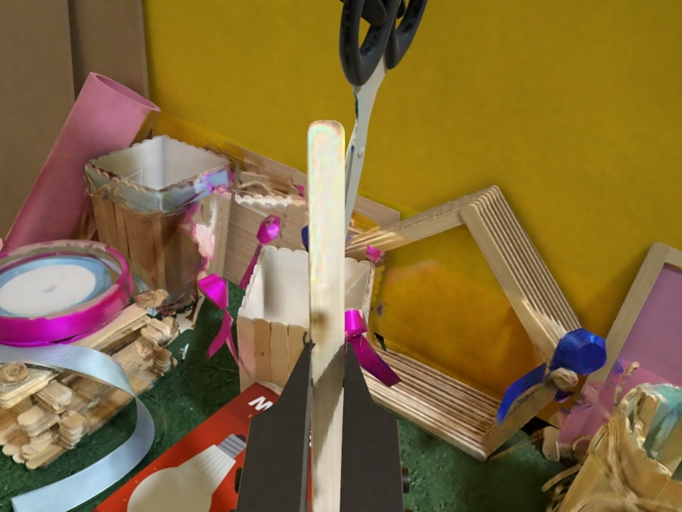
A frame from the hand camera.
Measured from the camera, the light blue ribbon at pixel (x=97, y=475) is 0.331 meters away.
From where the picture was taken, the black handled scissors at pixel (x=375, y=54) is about 0.205 meters away.
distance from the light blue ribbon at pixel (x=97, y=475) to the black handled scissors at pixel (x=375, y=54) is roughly 0.299 meters
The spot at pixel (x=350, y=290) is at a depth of 0.346 meters.
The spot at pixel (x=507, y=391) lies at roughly 0.325 meters from the camera.
